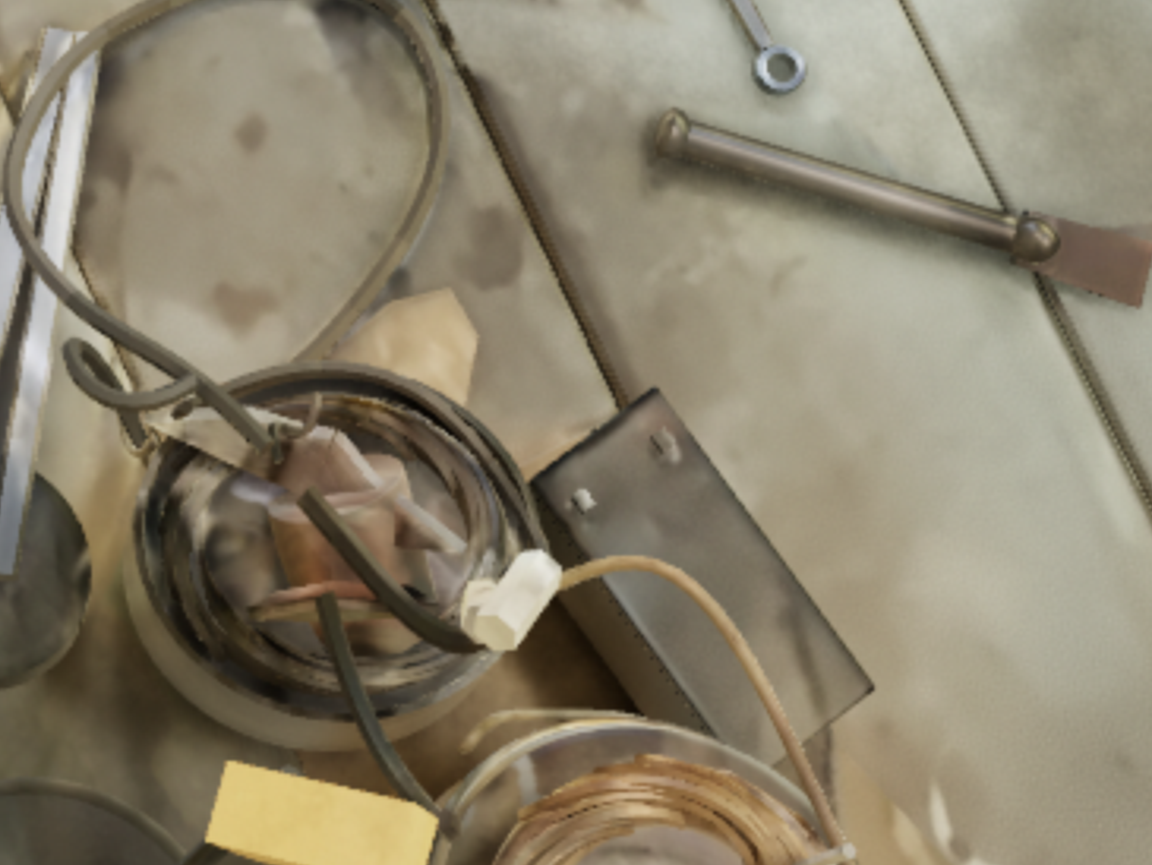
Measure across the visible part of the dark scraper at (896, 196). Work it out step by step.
Real size ~ 22.5 cm
Endpoints: (660, 122), (1148, 276)
Size in the image = sqrt((1148 - 660)**2 + (276 - 122)**2) = 512 px
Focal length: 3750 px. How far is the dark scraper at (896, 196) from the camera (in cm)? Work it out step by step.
Distance from the camera = focal length * real size / size in the image = 3750 * 22.5 / 512 = 164.8 cm
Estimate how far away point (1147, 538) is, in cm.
161.3
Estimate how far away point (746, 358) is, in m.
1.621
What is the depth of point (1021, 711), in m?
1.597
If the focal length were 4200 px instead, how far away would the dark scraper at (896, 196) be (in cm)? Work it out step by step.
Distance from the camera = focal length * real size / size in the image = 4200 * 22.5 / 512 = 184.6 cm
